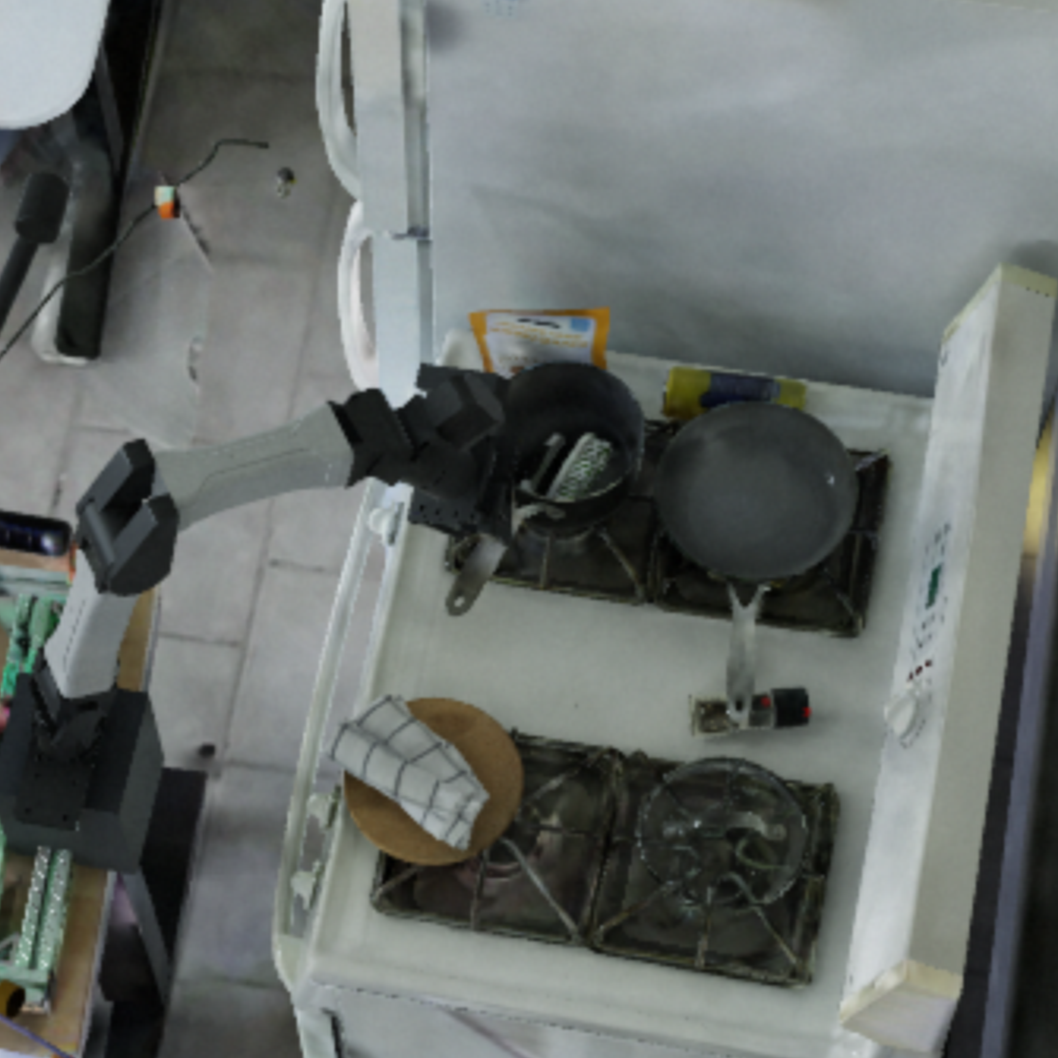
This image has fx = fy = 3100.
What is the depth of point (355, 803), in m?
3.117
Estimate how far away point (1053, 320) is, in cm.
302.6
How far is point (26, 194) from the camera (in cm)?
313.0
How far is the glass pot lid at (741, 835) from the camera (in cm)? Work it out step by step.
Physical size ≈ 17.0 cm
Opposite edges: (634, 835), (808, 835)
Size in the image = 808 − 634 = 174 px
Depth = focal length × physical size ÷ size in the image = 3100 × 17.0 ÷ 174 = 302.9 cm
